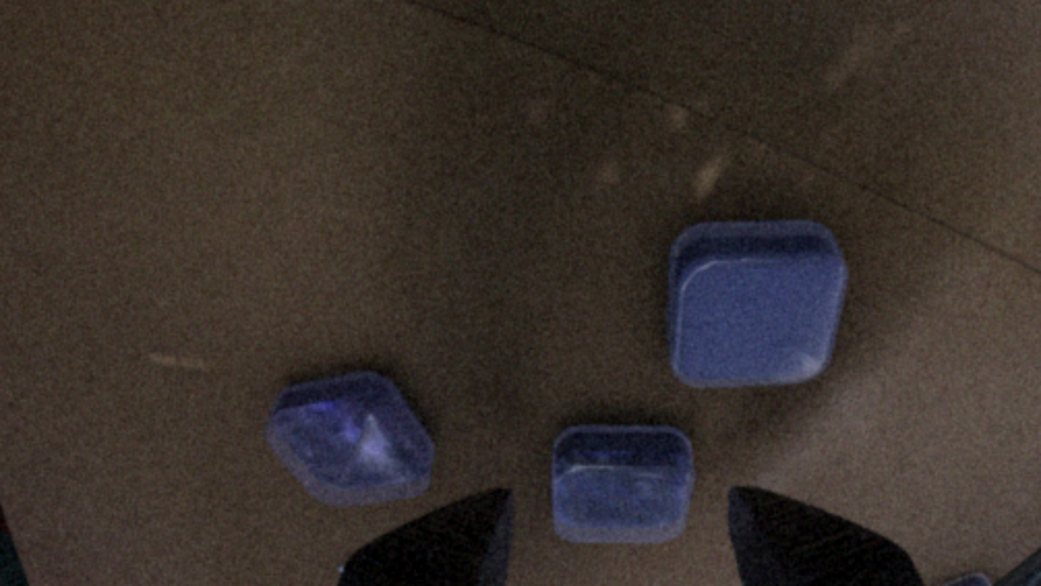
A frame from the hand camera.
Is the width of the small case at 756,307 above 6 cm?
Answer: no
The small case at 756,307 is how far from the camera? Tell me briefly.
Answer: Approximately 15.1 cm.
